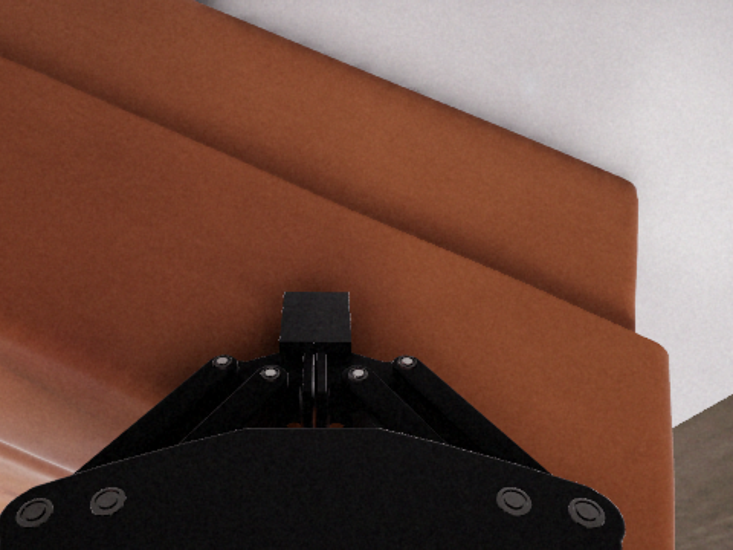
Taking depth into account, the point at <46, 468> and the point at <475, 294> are 162 millimetres apart.
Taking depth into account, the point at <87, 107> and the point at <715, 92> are 194 millimetres apart.
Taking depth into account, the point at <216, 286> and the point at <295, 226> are 30 millimetres apart.
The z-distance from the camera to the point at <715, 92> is 209 millimetres.
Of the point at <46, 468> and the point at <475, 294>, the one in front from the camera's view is the point at <475, 294>.
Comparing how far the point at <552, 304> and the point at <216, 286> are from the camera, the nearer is the point at <216, 286>.
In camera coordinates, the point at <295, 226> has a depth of 169 millimetres.
